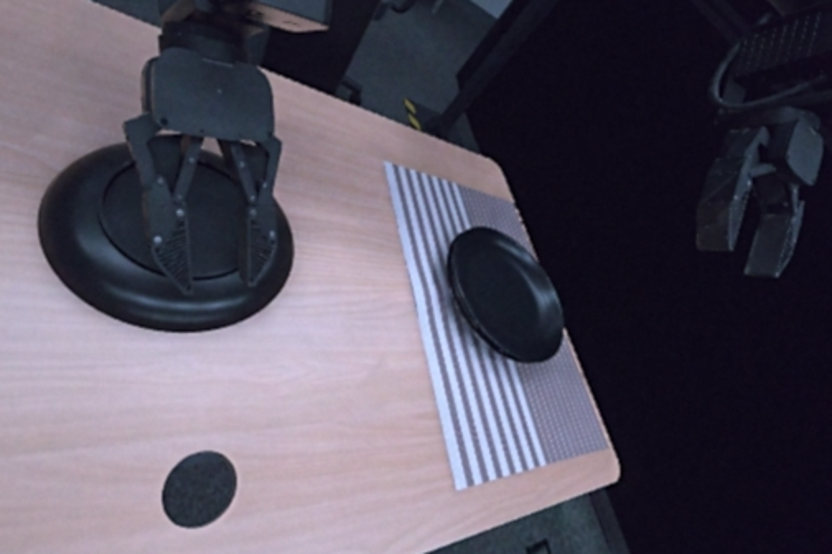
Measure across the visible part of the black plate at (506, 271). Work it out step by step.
Physical span ≈ 20.8 cm
Opposite edges: (464, 231), (549, 359)
Span in the image = √((549 - 464)² + (359 - 231)²) = 154 px
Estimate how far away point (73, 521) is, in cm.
22.5
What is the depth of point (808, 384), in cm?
79.5
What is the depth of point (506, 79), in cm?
164.4
